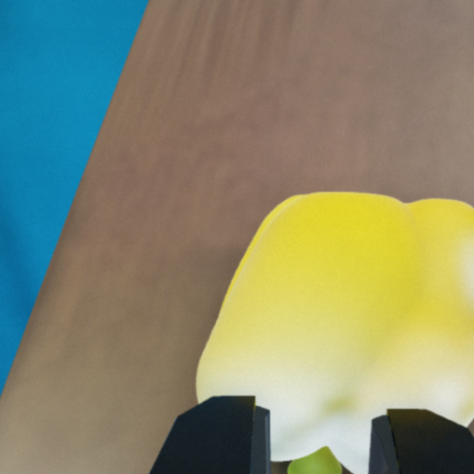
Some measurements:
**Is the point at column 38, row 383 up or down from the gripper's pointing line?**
down

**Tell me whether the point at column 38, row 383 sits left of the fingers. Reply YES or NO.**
YES

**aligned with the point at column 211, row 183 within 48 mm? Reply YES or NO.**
YES

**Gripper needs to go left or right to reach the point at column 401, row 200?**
right

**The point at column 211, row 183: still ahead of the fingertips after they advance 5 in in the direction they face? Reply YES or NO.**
NO

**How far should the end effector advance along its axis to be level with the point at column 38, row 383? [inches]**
1.5 in

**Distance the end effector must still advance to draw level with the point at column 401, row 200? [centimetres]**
8.6 cm

